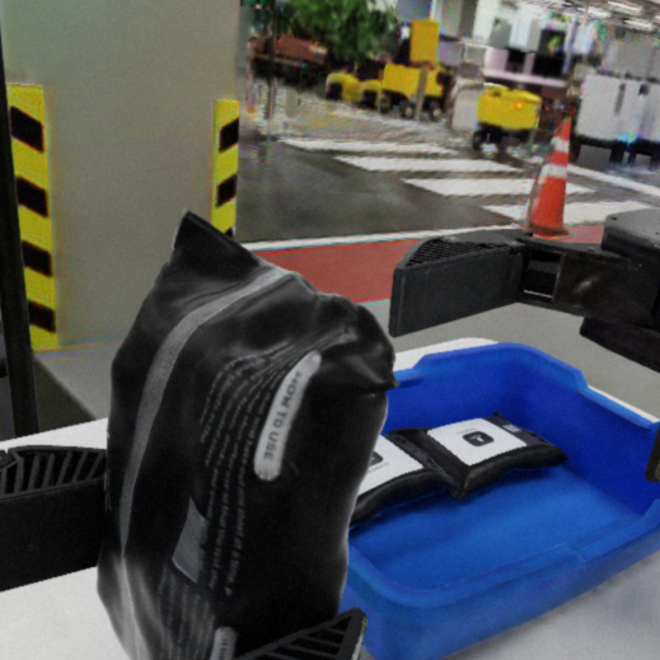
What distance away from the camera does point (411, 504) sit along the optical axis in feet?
1.729

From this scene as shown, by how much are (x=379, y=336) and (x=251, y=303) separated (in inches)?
1.40

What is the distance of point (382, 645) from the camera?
361 millimetres

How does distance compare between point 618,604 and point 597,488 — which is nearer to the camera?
point 618,604

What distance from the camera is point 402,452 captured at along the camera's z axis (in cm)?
51.9

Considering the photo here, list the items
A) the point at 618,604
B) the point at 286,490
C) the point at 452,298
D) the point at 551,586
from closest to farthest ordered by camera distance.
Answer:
1. the point at 286,490
2. the point at 452,298
3. the point at 551,586
4. the point at 618,604

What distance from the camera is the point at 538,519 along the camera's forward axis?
0.522m

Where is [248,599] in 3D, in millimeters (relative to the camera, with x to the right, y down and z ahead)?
(-15, 51, 137)

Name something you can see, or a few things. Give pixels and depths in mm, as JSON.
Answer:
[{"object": "black packet", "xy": [219, 412], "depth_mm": 140}]

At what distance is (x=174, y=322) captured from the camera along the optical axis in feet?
0.539

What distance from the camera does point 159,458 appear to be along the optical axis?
0.154 metres

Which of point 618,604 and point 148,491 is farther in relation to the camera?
point 618,604

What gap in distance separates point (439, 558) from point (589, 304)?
0.791ft

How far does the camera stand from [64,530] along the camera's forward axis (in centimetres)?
18.4

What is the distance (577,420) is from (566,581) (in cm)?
20.7

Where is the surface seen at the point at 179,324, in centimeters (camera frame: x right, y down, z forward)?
(-3.2, 0.0, 16.3)

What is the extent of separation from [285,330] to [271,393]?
0.074 feet

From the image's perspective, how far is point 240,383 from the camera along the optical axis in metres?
0.139
